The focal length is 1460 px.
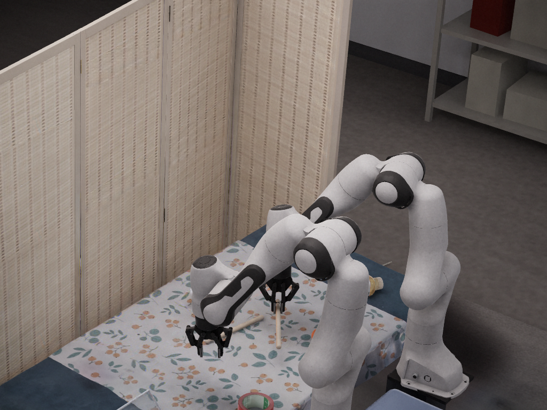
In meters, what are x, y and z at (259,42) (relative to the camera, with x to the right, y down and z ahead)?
(-0.050, -0.567, 5.108)

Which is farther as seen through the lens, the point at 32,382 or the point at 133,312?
the point at 133,312

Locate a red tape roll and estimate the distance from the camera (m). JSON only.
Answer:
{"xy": [266, 404], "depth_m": 4.240}

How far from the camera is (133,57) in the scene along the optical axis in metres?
4.53

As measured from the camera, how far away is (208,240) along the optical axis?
5445 millimetres

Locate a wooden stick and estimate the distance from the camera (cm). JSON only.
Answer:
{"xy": [278, 329], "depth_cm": 446.9}

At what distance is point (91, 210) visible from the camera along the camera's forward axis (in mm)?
4568

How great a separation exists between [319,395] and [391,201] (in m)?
0.59

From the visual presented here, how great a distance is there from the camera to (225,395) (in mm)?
4306

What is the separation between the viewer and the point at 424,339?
4.33 m

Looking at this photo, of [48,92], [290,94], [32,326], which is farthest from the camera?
[290,94]

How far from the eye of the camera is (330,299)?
379.5cm

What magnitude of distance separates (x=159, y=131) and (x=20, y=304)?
816 mm

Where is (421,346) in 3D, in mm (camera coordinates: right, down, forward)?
(441, 420, 4341)

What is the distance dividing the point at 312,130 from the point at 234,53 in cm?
41.8

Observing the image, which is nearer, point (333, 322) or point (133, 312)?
point (333, 322)

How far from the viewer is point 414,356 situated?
436.1cm

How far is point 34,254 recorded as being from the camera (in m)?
4.34

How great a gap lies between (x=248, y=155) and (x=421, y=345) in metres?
1.28
